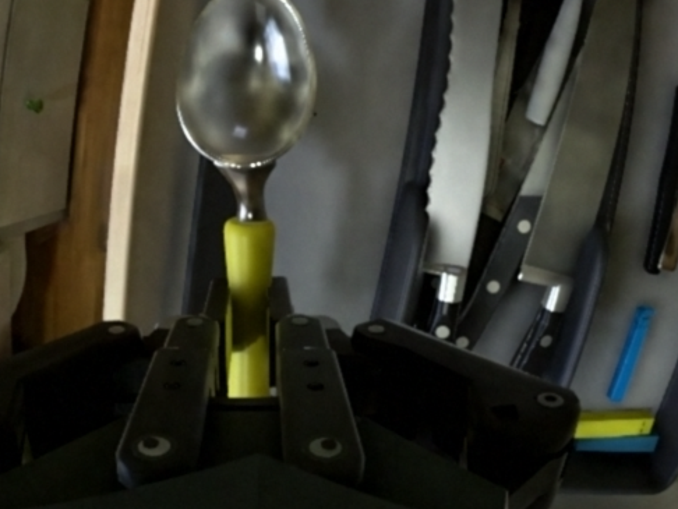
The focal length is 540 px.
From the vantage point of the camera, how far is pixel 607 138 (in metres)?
0.268

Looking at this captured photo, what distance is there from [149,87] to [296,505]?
209 mm

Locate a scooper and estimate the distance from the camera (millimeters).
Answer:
(267,43), 155 millimeters

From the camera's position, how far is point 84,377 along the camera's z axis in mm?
118

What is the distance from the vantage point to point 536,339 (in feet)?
0.982

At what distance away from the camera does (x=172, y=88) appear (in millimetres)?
237

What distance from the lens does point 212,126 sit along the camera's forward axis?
154 mm

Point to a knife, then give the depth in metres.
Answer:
(448, 194), 0.276 metres

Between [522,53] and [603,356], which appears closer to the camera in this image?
[522,53]

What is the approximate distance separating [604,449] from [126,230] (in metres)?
0.329

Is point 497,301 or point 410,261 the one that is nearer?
point 410,261

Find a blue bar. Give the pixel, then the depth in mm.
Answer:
(638,322), 303 mm

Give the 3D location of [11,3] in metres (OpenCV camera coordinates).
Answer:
(-0.542, -0.406, 0.700)

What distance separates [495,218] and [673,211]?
4.48 inches

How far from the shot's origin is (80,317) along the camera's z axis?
1150 mm

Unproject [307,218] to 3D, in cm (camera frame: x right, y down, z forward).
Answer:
(-1.8, -2.1, 31.1)

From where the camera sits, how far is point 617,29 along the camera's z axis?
0.249 m

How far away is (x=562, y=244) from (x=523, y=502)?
0.222 metres

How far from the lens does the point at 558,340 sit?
30.2cm

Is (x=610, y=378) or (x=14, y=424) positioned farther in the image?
(x=610, y=378)
